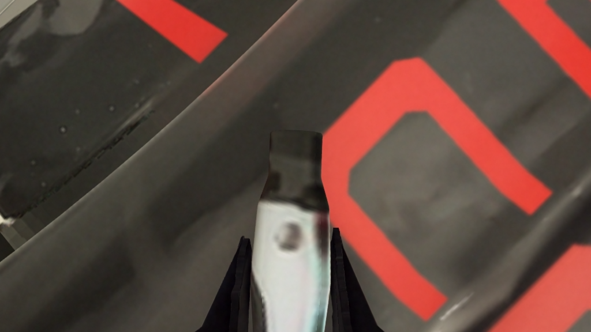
depth to the point at column 361, row 321:
10.0 cm
the point at column 289, row 275 depth estimate:
11.5 cm
distant one of the point at column 322, row 243, the point at column 344, row 327:
the point at column 322, row 243
